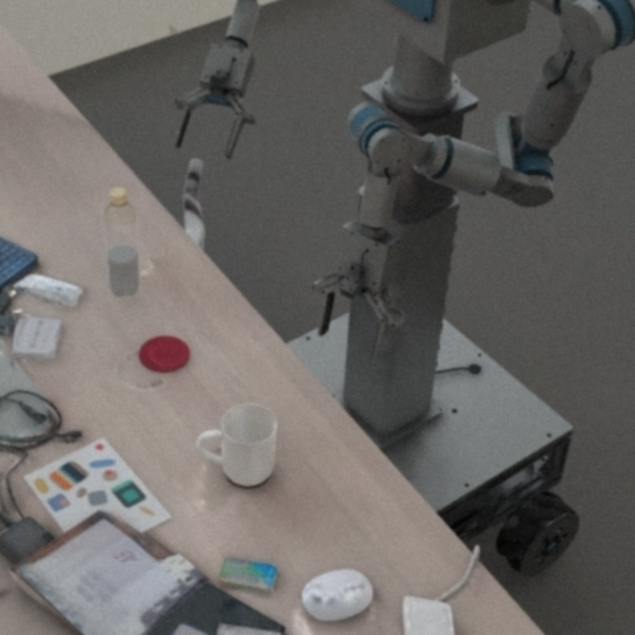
Along the optical axis, the clear bottle at [123, 218] is offset behind the booklet at [114, 603] by 0.39 m.
In camera coordinates, the black case at [190, 629] has a depth of 1.98 m.
The spot at [501, 3] sits 2.11 m from the camera.
